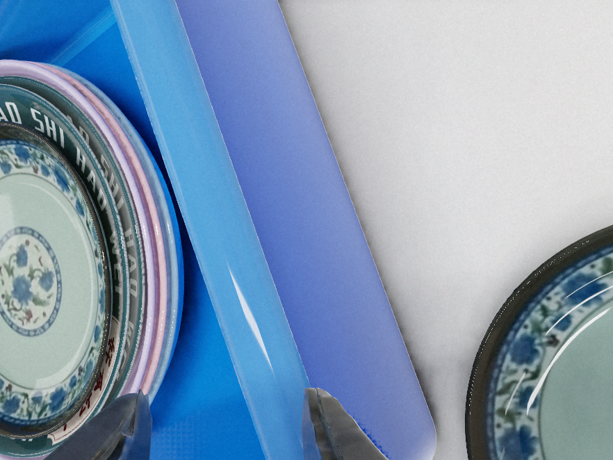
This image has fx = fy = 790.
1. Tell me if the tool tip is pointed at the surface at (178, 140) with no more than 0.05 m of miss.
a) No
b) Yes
b
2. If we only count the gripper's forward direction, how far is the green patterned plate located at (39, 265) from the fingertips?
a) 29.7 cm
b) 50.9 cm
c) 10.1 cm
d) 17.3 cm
d
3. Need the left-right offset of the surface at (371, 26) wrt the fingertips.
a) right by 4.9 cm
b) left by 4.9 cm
a
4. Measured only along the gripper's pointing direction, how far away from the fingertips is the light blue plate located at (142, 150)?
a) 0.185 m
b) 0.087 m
a
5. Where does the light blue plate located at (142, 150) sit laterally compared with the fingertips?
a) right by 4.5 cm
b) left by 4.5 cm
b
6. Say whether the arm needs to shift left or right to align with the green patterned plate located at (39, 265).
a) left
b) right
a
